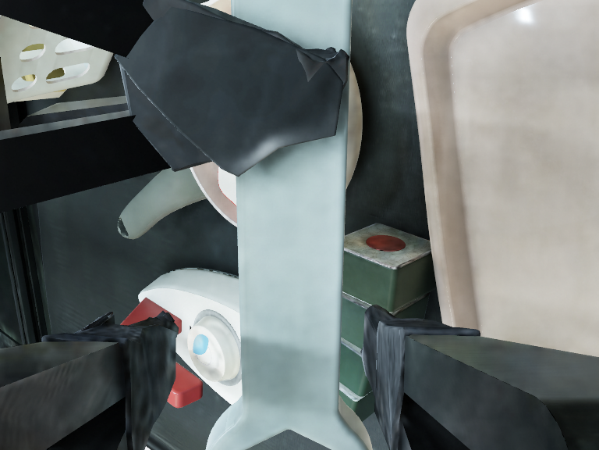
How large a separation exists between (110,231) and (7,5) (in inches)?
16.57

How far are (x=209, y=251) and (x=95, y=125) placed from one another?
0.31 metres

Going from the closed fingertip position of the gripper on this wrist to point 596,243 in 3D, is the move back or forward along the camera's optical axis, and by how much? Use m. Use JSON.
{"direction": "forward", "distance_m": 0.094}

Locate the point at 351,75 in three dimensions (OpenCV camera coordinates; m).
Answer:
(0.022, -0.063, 0.261)

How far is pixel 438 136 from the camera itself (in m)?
0.25

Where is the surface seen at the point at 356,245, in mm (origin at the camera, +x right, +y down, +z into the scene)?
(25, 9, 265)

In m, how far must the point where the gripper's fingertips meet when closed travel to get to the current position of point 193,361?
0.26

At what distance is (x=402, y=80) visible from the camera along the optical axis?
266 millimetres

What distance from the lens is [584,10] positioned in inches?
8.15

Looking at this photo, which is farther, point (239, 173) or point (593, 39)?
point (593, 39)

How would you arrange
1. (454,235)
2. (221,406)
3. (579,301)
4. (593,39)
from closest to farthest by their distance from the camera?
1. (593,39)
2. (579,301)
3. (454,235)
4. (221,406)

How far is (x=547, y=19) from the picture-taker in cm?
21.6

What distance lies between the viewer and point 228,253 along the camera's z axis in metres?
0.38

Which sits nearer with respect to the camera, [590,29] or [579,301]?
[590,29]

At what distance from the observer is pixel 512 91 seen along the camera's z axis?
23.1 centimetres

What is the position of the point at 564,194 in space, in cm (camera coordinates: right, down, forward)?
(9.7, -1.1, 22.6)

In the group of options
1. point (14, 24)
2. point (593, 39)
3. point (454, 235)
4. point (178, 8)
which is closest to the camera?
point (178, 8)

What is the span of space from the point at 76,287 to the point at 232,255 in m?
0.24

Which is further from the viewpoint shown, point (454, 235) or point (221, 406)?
point (221, 406)

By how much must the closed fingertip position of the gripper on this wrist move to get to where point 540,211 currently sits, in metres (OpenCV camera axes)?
(0.097, -0.027, 0.107)

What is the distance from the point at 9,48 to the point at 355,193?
0.679ft

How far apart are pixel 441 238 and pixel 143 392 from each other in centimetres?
17.6

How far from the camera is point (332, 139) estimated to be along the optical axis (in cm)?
10.7

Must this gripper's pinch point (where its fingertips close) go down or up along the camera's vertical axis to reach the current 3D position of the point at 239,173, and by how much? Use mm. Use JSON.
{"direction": "up", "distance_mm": 30}

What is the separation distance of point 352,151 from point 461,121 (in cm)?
4.7

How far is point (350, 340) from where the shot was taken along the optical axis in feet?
0.90

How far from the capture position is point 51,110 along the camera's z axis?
126 millimetres
